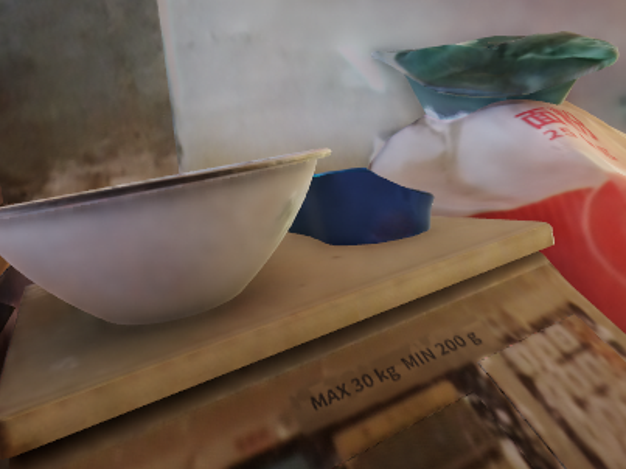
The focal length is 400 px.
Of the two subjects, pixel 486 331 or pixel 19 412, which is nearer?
pixel 19 412

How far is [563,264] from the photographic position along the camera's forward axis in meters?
0.396

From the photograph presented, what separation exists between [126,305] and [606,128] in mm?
533

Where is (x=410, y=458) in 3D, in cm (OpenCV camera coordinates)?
(3.2, 8.6, 19.3)

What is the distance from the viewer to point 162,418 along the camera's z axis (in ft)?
0.524

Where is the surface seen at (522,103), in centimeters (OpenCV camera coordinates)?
(20.1, -14.3, 47.5)

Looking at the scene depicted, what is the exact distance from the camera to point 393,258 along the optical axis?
257mm

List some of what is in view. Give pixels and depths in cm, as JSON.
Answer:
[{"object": "blue plastic packet", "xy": [351, 213], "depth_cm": 29.1}, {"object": "white bowl", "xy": [58, 241], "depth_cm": 13.5}]

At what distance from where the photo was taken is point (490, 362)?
0.237 meters

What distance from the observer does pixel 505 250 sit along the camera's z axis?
27.0 centimetres

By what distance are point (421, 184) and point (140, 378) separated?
39.4 centimetres

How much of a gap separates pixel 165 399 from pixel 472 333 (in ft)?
0.524

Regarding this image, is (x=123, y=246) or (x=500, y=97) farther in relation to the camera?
(x=500, y=97)

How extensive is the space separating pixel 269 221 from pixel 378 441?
99mm

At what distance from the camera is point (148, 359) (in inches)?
6.16

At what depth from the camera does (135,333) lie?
0.598 feet

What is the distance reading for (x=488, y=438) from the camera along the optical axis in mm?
212

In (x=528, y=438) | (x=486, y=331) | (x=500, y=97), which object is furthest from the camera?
(x=500, y=97)
